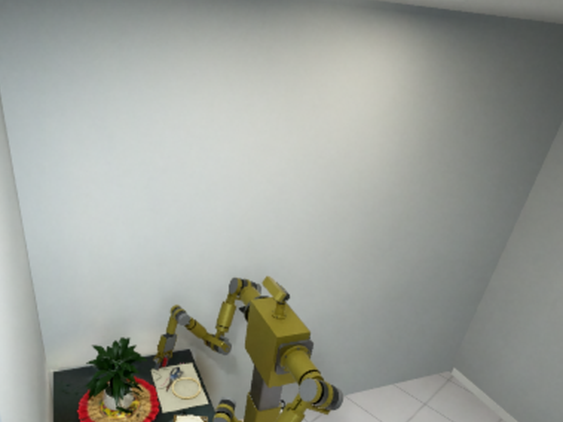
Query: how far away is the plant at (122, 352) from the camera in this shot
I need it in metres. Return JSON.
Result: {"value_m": 1.84}
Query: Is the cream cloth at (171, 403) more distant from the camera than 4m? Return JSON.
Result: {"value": false}
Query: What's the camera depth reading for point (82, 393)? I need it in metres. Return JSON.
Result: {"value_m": 1.89}
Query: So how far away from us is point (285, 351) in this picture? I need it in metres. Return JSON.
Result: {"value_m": 1.71}
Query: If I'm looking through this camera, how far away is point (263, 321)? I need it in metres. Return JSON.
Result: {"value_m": 1.83}
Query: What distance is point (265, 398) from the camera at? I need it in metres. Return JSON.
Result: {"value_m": 1.95}
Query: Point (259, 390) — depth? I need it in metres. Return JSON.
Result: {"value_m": 1.94}
